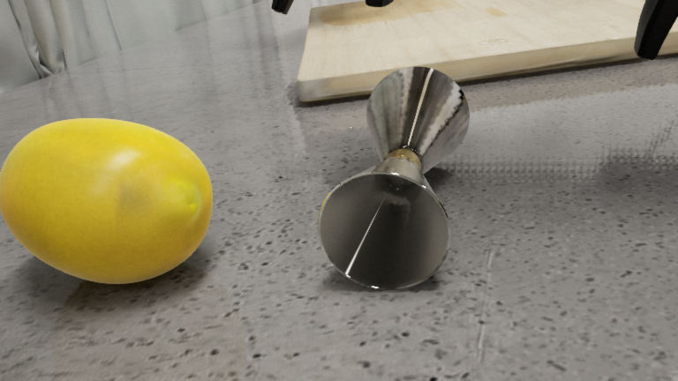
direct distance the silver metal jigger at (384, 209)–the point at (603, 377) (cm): 9.9
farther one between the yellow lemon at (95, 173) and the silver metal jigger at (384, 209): silver metal jigger
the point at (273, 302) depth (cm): 22.3
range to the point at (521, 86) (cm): 42.4
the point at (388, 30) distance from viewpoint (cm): 57.2
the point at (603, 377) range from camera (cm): 16.8
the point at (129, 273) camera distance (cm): 22.8
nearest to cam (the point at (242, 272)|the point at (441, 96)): point at (242, 272)
